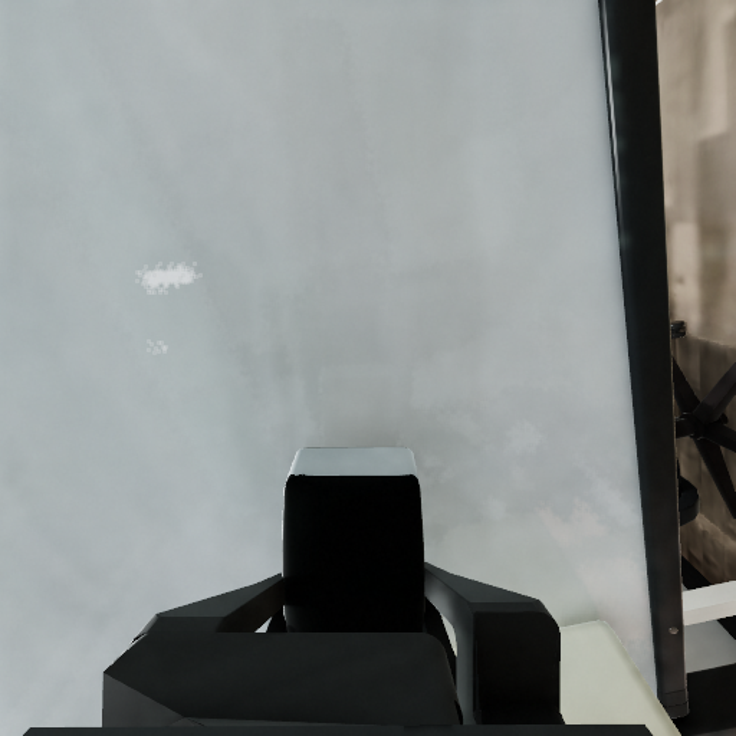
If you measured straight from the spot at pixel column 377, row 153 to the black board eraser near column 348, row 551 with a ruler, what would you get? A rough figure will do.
About 16 centimeters, straight-line.
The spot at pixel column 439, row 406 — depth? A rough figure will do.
Looks like 20 centimeters.
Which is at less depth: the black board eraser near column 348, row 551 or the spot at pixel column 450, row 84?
Looks like the black board eraser near column 348, row 551.
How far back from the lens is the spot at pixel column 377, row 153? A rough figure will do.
Estimated at 16 centimeters.
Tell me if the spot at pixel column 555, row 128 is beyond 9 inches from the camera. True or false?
false
